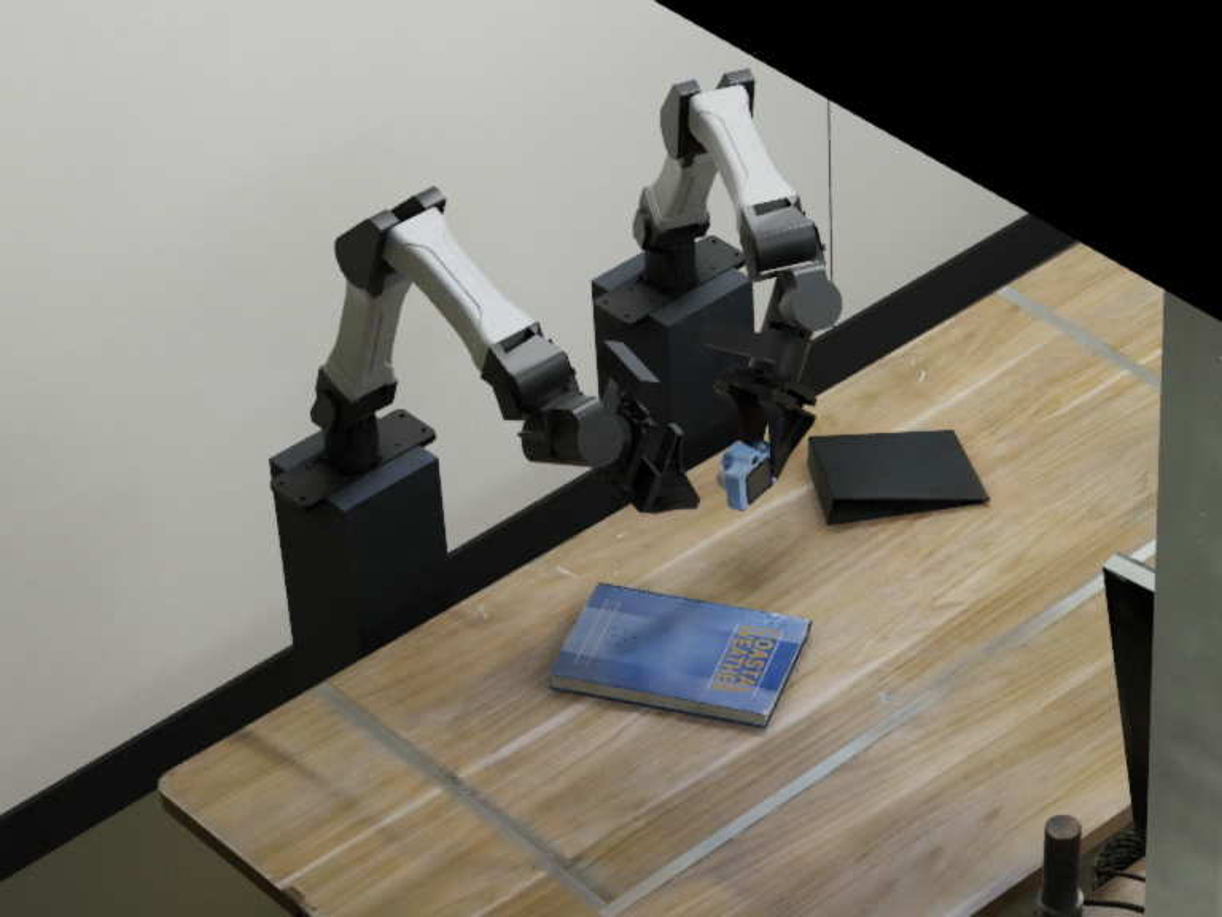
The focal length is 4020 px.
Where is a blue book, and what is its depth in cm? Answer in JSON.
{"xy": [710, 639], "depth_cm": 432.7}
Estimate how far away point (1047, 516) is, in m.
4.500
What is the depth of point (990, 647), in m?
4.327
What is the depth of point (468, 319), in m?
4.233
